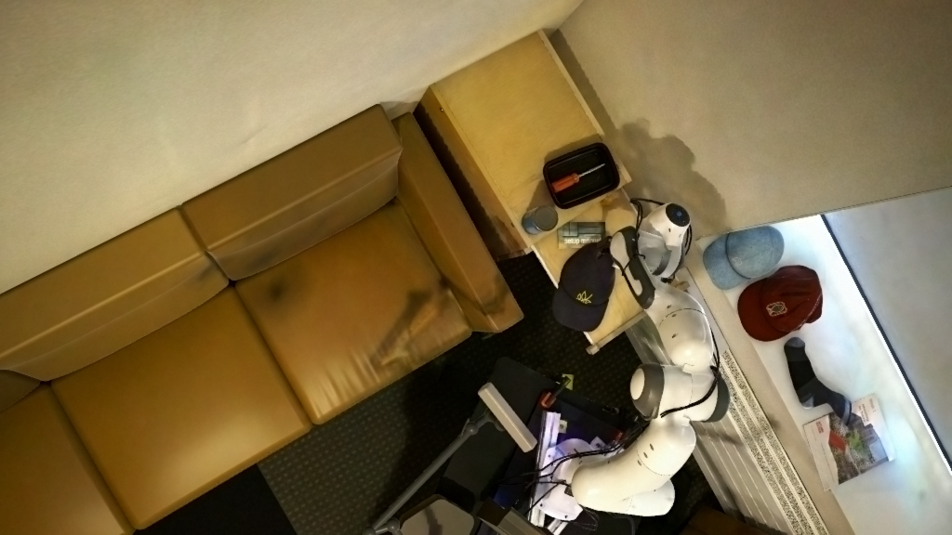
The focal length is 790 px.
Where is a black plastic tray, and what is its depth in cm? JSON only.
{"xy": [561, 169], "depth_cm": 234.7}
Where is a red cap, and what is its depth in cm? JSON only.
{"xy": [772, 309], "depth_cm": 236.8}
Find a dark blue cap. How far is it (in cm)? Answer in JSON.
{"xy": [589, 288], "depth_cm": 234.0}
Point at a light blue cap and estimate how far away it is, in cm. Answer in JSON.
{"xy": [733, 248], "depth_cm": 235.8}
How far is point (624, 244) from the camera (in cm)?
190.8
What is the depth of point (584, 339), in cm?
311.2
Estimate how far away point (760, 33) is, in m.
1.718
